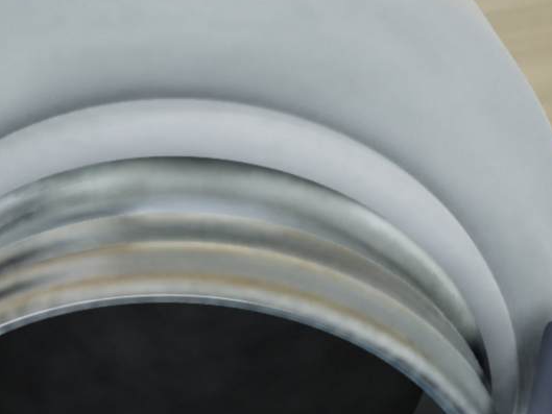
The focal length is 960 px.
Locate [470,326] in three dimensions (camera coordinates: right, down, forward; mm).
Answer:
(18, 11, 88)

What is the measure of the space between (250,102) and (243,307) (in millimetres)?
23

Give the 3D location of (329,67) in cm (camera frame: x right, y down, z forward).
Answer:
(0.5, -1.2, 8.6)

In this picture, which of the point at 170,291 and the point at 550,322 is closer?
the point at 170,291

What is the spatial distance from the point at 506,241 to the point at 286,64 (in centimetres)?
2.9

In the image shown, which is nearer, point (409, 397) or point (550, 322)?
point (550, 322)

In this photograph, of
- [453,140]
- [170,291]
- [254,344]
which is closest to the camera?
[170,291]

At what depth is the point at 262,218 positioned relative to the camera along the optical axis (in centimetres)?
7.7

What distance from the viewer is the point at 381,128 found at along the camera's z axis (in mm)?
87

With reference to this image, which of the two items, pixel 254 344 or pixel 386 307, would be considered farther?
pixel 254 344

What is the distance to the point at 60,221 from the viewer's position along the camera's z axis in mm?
76

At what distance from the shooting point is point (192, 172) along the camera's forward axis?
7.9 cm

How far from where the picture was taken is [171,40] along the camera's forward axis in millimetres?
84

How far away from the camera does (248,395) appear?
15.8 centimetres

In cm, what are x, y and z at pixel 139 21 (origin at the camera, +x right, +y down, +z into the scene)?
(-1.2, -1.6, 8.4)

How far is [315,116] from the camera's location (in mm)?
86

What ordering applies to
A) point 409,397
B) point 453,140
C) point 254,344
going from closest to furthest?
point 453,140 → point 409,397 → point 254,344

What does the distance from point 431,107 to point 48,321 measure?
0.303 feet

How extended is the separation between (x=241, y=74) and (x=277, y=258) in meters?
0.021

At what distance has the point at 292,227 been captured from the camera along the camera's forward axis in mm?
77

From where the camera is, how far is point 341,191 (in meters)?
0.082
